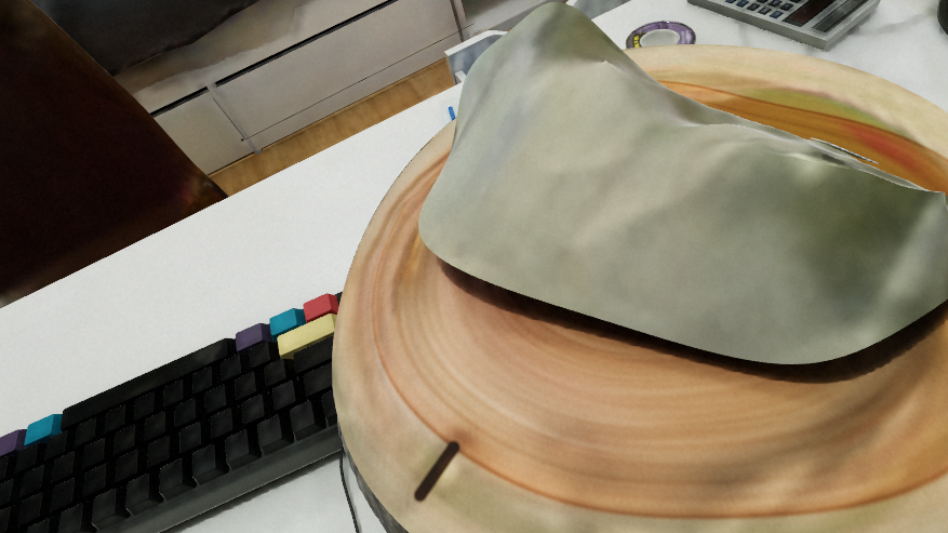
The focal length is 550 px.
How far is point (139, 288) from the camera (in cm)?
44.8
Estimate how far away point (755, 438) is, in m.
0.213
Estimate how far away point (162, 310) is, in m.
0.424
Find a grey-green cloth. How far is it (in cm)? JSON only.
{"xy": [738, 271], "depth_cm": 21.9}
